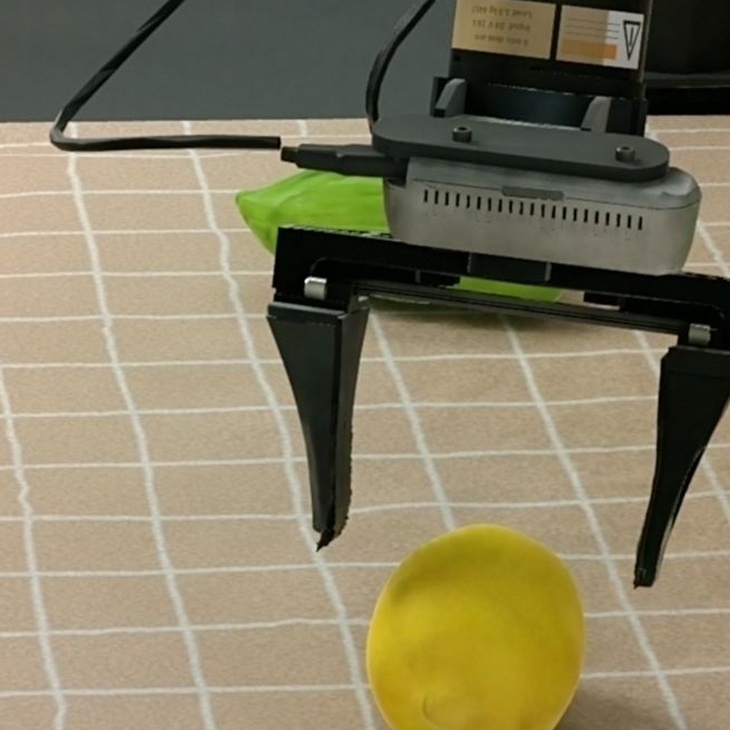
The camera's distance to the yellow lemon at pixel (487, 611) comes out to 115.2 cm.
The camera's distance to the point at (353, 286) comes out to 117.1 cm.
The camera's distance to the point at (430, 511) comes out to 132.6 cm.
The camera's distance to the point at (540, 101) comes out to 113.1 cm.
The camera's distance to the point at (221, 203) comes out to 155.9 cm.
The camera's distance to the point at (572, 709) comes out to 121.5 cm.
